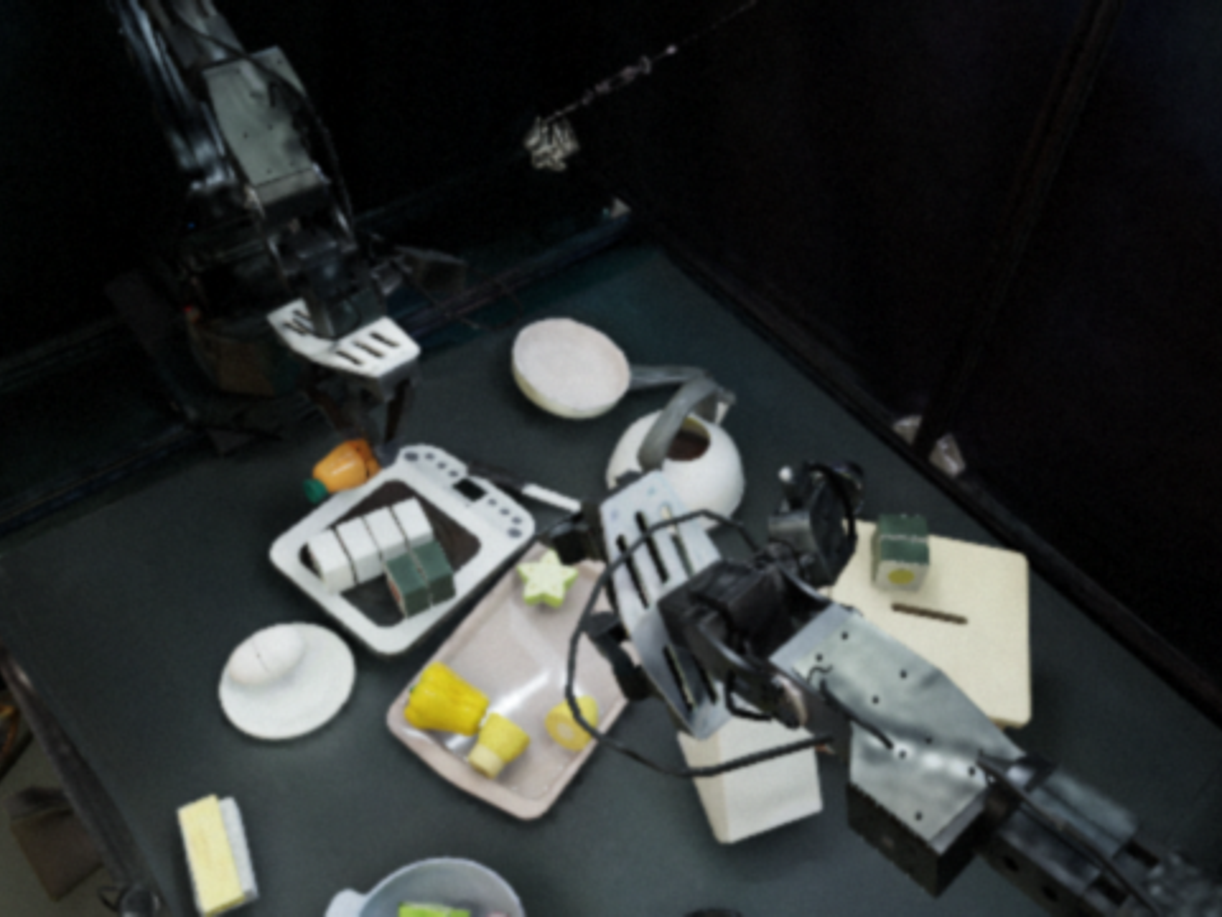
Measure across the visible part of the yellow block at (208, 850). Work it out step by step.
True size ≈ 7.8 cm
Edge pixels: (195, 802), (225, 909)
Size in the image = √((225 - 195)² + (909 - 802)²) = 111 px
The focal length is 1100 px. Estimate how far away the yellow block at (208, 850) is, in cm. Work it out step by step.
Distance = focal length · true size / size in the image = 1100 · 7.8 / 111 = 77.3 cm
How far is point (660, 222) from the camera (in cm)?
126.0
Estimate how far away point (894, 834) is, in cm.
42.2
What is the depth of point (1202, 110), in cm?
70.9
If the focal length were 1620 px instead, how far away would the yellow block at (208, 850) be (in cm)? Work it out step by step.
Distance = focal length · true size / size in the image = 1620 · 7.8 / 111 = 113.8 cm
